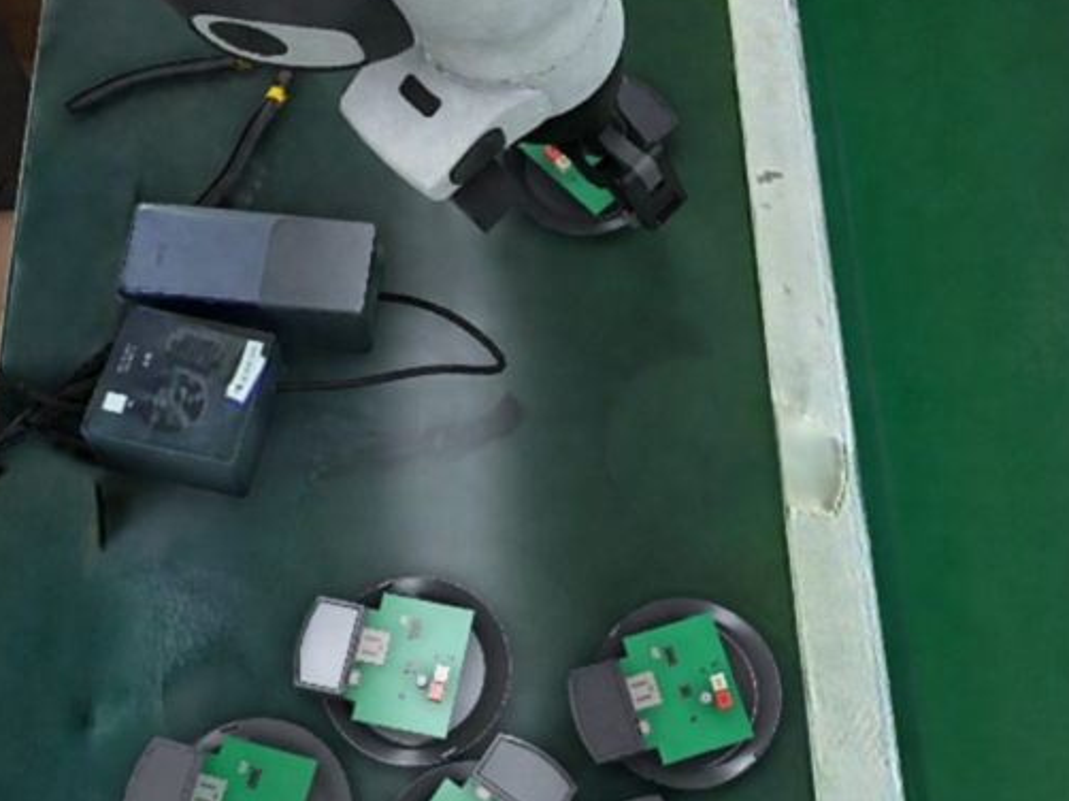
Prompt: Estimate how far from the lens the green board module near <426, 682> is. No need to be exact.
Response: 76 cm

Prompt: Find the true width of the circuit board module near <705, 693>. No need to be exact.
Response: 9 cm

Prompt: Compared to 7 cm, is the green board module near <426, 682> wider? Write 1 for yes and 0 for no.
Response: 1

